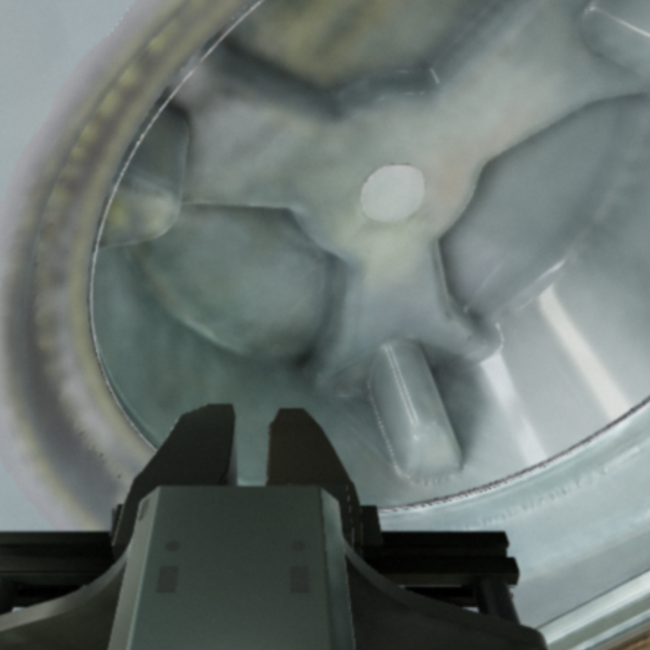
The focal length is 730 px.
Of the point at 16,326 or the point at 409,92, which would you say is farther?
the point at 409,92

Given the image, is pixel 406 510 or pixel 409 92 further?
pixel 406 510

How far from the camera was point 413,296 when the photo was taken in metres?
0.34

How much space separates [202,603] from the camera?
0.274 feet

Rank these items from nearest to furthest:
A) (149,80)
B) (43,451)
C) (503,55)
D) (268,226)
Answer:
(149,80), (43,451), (503,55), (268,226)

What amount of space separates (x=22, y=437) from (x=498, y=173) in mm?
223

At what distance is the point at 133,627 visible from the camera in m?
0.08

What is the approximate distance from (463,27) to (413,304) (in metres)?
0.12

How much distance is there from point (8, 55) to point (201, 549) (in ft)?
0.31

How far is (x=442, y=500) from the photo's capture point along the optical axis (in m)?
0.32

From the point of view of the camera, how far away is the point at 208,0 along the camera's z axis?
0.16 m

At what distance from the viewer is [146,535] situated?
0.09 m

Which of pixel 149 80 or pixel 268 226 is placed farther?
pixel 268 226

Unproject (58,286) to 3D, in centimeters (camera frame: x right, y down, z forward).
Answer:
(-7.2, -1.0, 19.5)

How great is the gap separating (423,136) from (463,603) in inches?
7.55

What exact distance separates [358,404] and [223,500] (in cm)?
26.2

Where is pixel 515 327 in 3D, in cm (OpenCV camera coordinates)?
(9.2, 0.2, 36.5)

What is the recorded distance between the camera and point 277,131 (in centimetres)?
26.7

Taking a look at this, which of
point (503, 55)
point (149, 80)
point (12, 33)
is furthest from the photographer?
point (503, 55)

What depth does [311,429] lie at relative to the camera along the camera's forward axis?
0.521ft

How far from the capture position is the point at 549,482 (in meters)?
0.32

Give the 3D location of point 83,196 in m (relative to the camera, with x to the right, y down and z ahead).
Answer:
(-0.060, -0.032, 0.180)

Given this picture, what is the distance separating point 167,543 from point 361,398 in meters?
0.27
